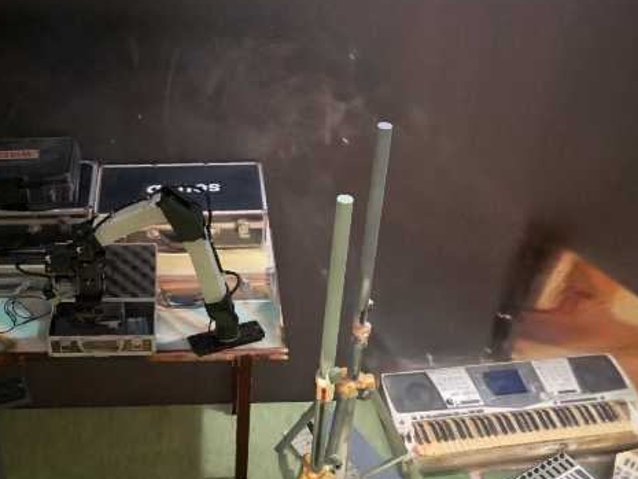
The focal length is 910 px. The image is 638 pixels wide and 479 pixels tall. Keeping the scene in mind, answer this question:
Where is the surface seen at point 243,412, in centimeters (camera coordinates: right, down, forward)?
(-23.4, 53.5, 280.8)

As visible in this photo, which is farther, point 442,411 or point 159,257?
point 442,411

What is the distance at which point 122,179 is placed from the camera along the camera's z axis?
2644 mm

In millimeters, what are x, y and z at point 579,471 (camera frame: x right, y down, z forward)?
(898, 798, 3098)

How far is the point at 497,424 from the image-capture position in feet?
10.341

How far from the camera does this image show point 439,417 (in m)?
3.148

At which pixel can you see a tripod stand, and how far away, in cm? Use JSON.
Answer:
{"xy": [346, 405], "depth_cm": 256.0}

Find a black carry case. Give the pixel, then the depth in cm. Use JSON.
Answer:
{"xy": [50, 181], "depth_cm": 243.1}

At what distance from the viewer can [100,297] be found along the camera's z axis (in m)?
2.272

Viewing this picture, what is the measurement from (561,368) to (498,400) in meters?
0.299

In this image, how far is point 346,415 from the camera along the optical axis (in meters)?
2.655

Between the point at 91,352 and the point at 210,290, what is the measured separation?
0.345m

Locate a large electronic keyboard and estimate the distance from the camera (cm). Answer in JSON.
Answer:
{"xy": [475, 428], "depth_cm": 313.9}

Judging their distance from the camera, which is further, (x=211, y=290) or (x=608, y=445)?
(x=608, y=445)

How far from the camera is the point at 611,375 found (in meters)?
3.369

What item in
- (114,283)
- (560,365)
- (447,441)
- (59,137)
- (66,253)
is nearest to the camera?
(66,253)

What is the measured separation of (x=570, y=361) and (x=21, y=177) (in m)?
2.067

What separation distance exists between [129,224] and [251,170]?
0.631 metres

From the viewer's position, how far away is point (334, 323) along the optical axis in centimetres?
202.9

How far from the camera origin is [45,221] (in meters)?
2.485
